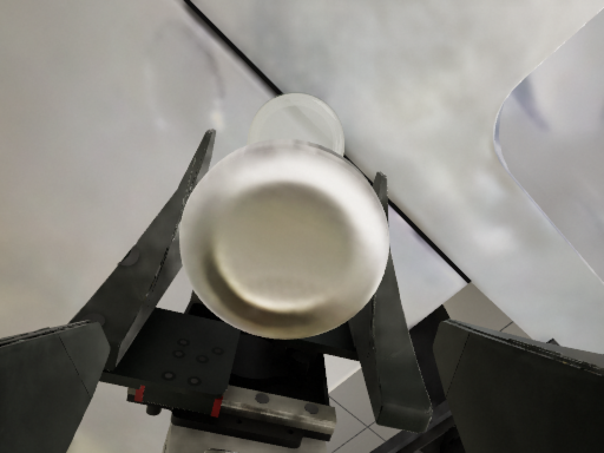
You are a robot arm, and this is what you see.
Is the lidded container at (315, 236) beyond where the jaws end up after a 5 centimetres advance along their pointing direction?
no

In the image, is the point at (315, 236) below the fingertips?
no

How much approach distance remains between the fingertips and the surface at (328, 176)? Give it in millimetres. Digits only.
30

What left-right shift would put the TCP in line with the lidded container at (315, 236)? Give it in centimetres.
right by 1.3

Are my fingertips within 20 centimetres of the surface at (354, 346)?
yes

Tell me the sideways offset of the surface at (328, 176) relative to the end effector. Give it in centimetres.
right by 1.6

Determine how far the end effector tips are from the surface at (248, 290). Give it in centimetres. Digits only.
2.8

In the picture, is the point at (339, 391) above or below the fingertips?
below

